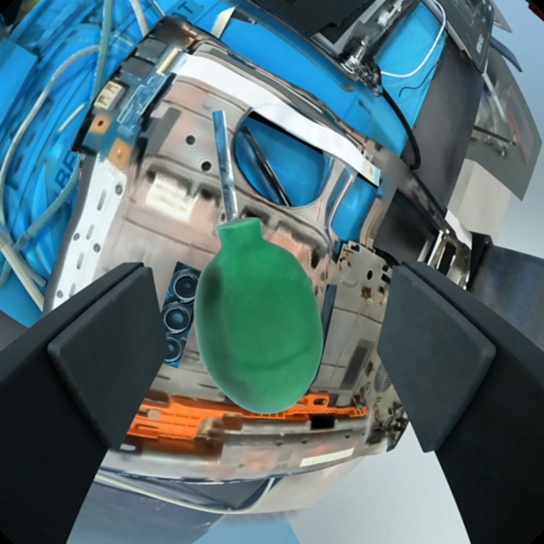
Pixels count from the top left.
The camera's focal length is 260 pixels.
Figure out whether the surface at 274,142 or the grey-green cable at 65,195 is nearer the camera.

grey-green cable at 65,195

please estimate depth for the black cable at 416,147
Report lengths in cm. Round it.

18

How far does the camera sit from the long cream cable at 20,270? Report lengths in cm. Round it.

9

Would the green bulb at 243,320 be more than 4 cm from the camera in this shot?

yep

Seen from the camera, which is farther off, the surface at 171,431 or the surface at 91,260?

surface at 171,431

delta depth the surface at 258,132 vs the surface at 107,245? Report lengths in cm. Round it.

4

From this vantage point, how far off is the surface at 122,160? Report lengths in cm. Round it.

9

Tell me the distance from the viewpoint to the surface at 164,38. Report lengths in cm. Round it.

8

